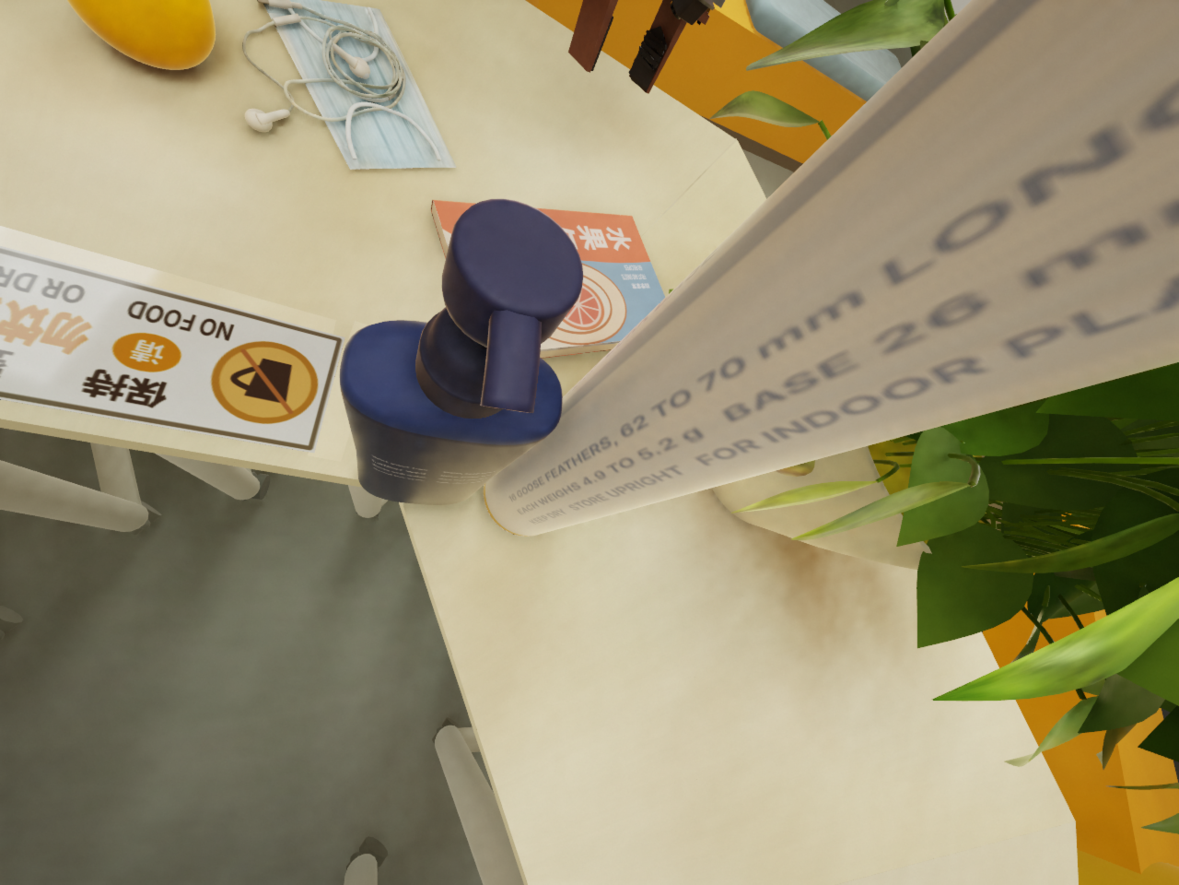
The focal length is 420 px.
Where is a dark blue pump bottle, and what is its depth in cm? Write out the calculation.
Location: (390, 407)
Edge pixels: (344, 407), (558, 423)
Size in pixels = sqrt((558 - 344)^2 + (423 - 407)^2) = 215 px
Actual size ≈ 7.4 cm
Distance from the camera = focal length * actual size / size in pixels = 420 * 7.4 / 215 = 14.5 cm
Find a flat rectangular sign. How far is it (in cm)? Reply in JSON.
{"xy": [115, 368], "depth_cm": 24.1}
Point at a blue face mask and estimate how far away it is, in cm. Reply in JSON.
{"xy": [379, 147], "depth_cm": 35.5}
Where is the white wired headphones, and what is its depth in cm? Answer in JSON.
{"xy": [265, 119], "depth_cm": 30.9}
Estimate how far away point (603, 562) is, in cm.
34.2
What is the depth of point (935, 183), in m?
0.060
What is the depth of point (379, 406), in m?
0.136
